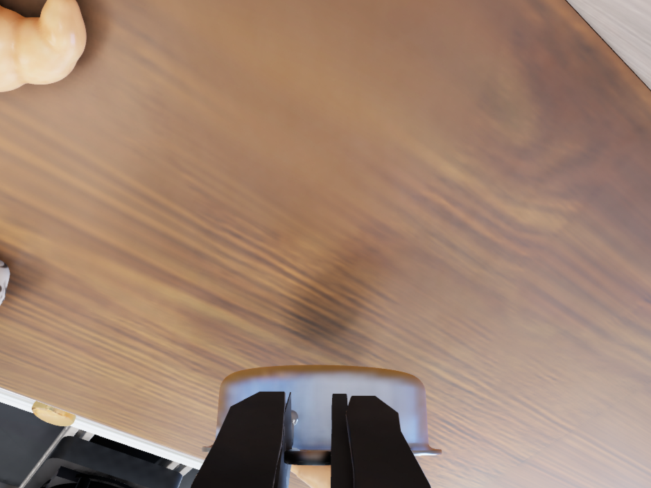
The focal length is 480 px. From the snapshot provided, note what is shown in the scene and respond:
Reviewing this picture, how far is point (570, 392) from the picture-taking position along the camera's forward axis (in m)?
0.289

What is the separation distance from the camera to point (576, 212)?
0.687 ft

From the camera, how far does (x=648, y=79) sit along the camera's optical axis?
161 millimetres

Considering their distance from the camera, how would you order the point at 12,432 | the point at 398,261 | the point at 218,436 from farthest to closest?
1. the point at 12,432
2. the point at 398,261
3. the point at 218,436

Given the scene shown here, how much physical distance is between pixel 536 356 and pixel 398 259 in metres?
0.109

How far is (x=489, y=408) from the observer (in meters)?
0.301

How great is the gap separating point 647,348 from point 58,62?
30.9 cm

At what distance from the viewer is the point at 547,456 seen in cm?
33.5

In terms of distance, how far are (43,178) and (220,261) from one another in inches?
3.26

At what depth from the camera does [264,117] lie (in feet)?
0.604

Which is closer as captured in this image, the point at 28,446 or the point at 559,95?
the point at 559,95

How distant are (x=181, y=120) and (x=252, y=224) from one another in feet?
0.180

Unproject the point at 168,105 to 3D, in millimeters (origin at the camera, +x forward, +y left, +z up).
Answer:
(182, 60, 53)

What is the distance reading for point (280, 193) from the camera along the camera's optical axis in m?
0.205

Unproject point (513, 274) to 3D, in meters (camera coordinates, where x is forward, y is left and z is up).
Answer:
(0.232, -0.091, -0.015)

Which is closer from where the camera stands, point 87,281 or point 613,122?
point 613,122

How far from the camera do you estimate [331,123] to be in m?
0.185
